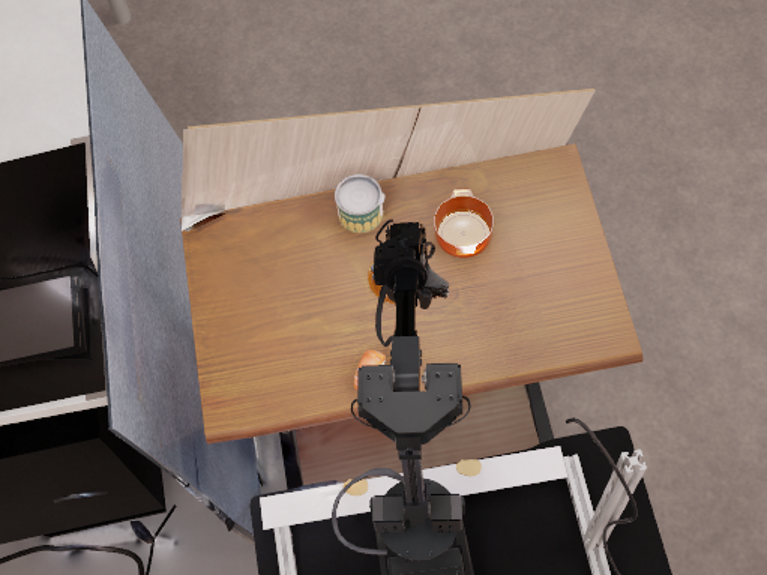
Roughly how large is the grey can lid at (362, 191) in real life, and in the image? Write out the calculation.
Physical span ≈ 6.7 cm
Edges: (337, 206), (378, 183)
Apparent span = sqrt((378 - 337)^2 + (206 - 183)^2) = 47 px
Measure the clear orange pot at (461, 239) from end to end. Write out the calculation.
Physical span ≈ 9.1 cm
Edges: (439, 204), (487, 247)
Apparent span = sqrt((487 - 439)^2 + (247 - 204)^2) = 64 px
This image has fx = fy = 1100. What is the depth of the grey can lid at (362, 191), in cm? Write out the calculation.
Depth = focal length * physical span / apparent span = 1100 * 6.7 / 47 = 156.8 cm
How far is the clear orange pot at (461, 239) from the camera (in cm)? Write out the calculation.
Depth = focal length * physical span / apparent span = 1100 * 9.1 / 64 = 156.4 cm
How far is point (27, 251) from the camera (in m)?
1.60
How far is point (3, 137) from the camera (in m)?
1.70
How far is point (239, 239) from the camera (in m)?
1.60
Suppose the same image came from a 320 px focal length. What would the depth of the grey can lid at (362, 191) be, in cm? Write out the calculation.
Depth = focal length * physical span / apparent span = 320 * 6.7 / 47 = 45.6 cm
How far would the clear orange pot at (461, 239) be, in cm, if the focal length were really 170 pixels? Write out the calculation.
Depth = focal length * physical span / apparent span = 170 * 9.1 / 64 = 24.2 cm
